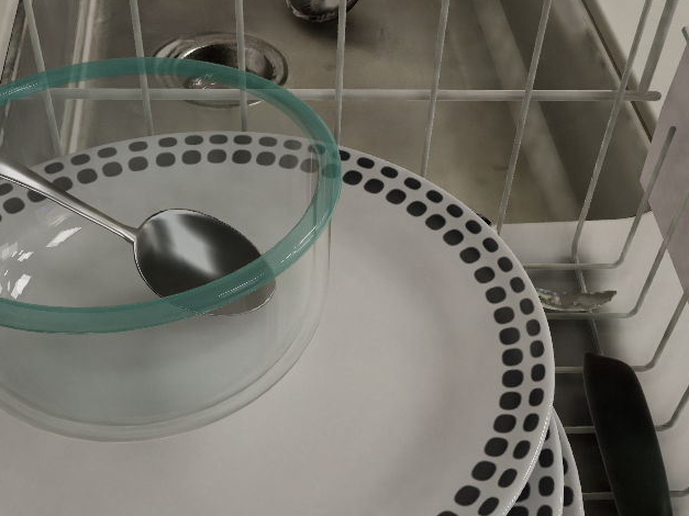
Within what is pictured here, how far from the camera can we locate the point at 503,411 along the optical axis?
334 millimetres

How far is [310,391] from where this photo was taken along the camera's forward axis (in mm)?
357

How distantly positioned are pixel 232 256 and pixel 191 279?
2.2 centimetres

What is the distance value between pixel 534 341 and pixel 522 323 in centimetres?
1.1

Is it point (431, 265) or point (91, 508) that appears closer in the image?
point (91, 508)

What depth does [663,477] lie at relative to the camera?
413 mm

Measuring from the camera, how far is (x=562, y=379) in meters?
0.476

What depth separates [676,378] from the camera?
0.480 meters

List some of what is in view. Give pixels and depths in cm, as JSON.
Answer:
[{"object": "kitchen knife", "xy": [625, 455], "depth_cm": 41.6}, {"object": "utensil", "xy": [552, 301], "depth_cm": 48.2}, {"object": "spoon", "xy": [163, 261], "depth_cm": 37.2}]

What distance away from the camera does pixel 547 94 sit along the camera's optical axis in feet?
1.572

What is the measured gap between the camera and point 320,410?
35.0 centimetres

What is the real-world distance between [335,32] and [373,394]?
0.634 meters

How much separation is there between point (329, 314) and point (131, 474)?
0.102m

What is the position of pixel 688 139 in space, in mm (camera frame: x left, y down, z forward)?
(-164, -56, 458)

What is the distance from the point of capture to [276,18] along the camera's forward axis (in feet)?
3.100

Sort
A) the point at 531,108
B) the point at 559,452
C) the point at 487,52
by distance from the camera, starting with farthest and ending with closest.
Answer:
1. the point at 487,52
2. the point at 531,108
3. the point at 559,452

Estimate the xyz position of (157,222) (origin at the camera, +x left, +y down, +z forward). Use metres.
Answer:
(0.073, -0.014, 0.379)

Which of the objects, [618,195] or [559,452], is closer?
[559,452]
